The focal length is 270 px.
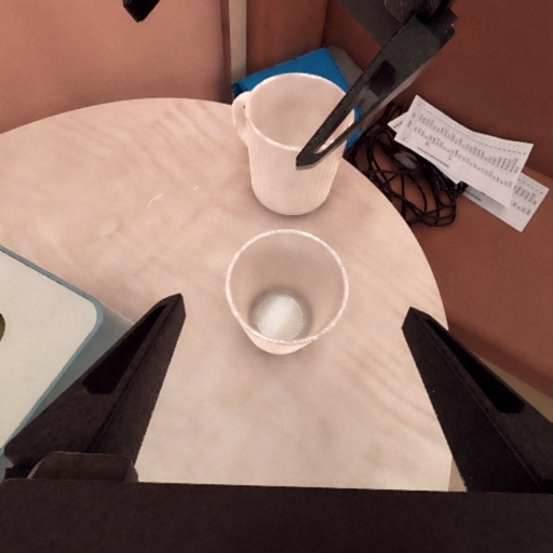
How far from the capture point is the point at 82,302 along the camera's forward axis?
0.164 meters

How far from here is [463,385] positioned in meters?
0.083

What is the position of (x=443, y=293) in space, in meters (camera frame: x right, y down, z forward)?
(0.353, 0.035, 0.580)

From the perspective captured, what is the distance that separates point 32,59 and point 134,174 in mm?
205

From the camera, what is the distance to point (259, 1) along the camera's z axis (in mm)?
528

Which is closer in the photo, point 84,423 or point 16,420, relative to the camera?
point 84,423

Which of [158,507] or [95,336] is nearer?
[158,507]

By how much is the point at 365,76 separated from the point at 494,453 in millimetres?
136

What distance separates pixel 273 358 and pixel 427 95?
32.76 inches

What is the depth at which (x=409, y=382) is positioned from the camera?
241 mm

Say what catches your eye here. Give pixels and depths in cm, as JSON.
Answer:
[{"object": "white cup without handle", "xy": [279, 302], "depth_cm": 25.7}, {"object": "black cables", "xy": [453, 192], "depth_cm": 66.6}, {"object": "white printed paper", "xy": [433, 140], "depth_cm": 67.0}]

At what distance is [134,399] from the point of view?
7.8cm

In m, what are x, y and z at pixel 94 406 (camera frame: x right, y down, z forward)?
(-0.045, 0.033, 0.068)

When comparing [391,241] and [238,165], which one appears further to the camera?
[238,165]

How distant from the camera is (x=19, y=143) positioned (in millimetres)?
322

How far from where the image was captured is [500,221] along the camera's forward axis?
65.2cm

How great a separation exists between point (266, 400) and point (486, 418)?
0.602 ft

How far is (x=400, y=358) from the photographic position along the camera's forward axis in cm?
24.8
